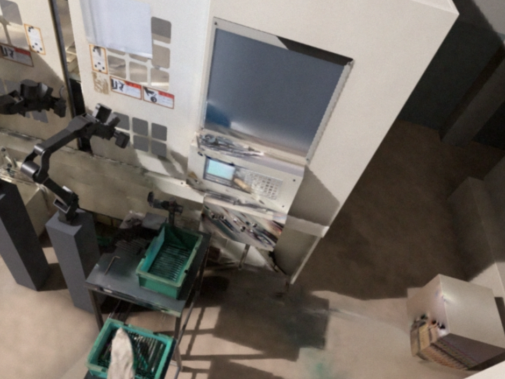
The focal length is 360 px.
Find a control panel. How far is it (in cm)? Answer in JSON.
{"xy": [232, 179], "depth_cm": 171.6}
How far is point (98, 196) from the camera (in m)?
2.306
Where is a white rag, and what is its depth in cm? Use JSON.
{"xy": [121, 350], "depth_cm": 148.2}
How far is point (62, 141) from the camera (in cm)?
135.5
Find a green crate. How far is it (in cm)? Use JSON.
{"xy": [99, 370], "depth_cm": 141.1}
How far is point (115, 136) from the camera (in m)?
1.575
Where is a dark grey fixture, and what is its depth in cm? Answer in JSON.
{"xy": [169, 207], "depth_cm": 171.2}
